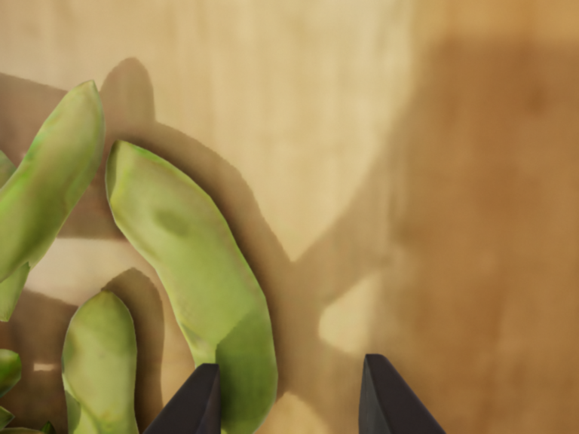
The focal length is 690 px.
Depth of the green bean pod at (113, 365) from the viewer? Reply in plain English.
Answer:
About 4.6 in.
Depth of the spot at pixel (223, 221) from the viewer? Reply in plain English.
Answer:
About 4.3 in.
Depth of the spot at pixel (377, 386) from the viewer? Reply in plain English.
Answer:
About 3.7 in.
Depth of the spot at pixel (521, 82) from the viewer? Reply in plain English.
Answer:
About 4.2 in.
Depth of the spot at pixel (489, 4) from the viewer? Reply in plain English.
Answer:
About 4.1 in.
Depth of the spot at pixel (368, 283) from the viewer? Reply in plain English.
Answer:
About 4.7 in.
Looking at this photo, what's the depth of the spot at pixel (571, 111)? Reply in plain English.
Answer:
Estimated at 4.2 in.
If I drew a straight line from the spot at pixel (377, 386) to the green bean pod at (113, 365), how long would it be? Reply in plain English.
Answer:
Estimated: 1.9 in.
